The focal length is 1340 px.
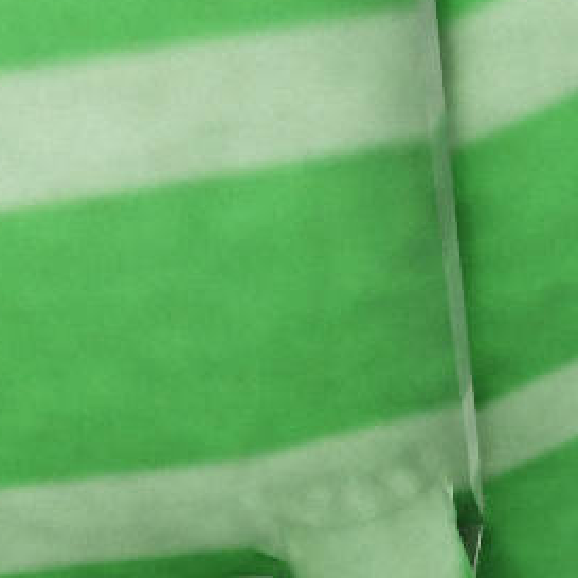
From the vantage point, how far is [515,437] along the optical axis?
0.088 meters

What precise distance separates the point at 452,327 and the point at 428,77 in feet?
0.052

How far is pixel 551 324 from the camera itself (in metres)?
0.081

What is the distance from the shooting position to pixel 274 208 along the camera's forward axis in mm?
67

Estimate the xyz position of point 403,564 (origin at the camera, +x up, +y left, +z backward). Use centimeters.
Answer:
(-1.6, -0.7, -7.8)

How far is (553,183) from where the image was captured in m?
0.074

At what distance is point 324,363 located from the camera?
0.074 metres

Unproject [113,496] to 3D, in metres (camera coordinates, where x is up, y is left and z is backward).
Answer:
(-0.012, 0.010, -0.078)

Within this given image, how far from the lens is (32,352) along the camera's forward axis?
0.072m

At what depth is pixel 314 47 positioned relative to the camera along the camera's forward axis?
62 millimetres

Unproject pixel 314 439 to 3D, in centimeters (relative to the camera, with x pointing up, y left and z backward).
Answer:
(-0.8, -0.1, -7.7)

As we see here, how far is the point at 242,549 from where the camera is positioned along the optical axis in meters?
0.082

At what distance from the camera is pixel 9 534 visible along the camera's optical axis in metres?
0.080
